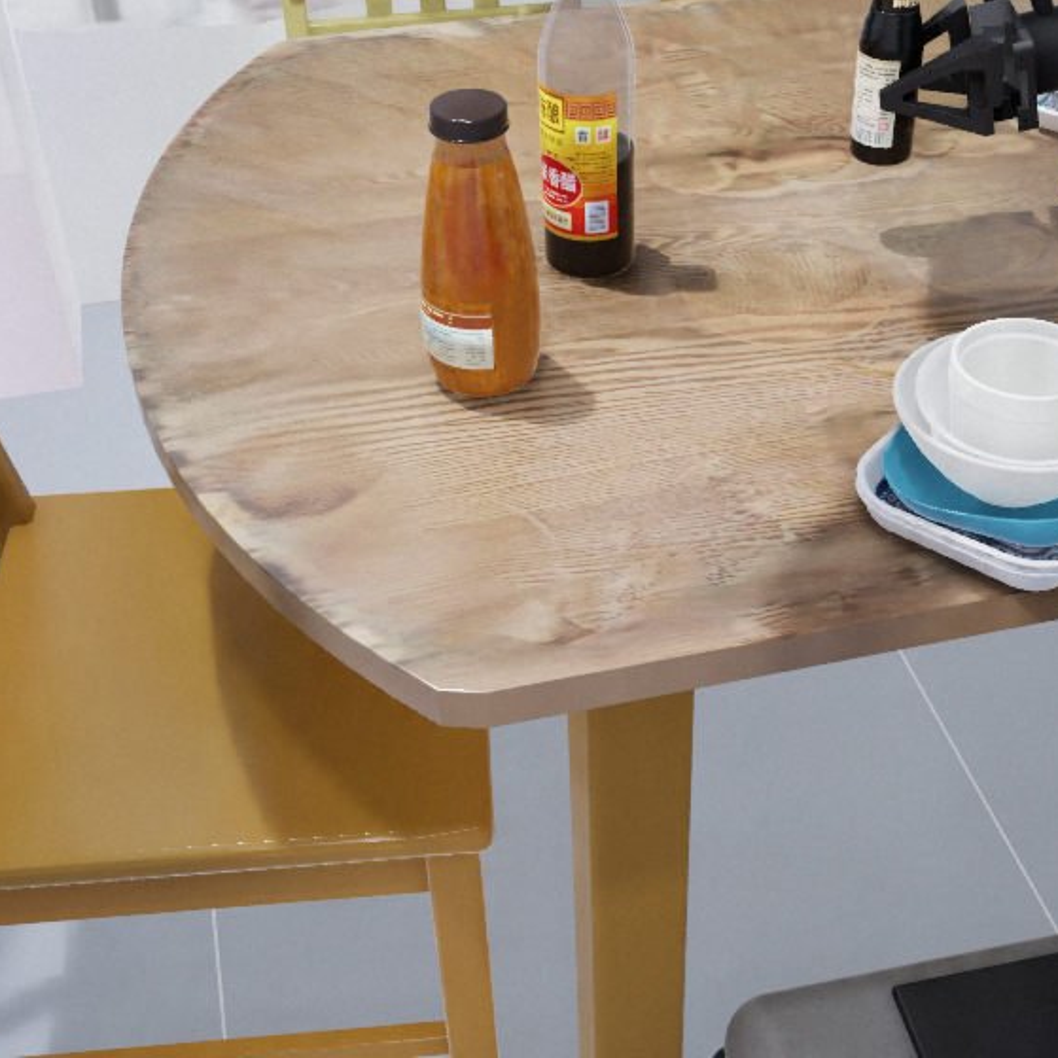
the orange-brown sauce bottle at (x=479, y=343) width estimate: 2.8 inches.
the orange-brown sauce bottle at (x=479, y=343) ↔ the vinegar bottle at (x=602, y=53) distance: 8.3 inches.
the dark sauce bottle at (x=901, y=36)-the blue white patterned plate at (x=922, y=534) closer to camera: The blue white patterned plate.
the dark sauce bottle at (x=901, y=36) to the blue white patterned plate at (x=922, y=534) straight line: 15.1 inches.
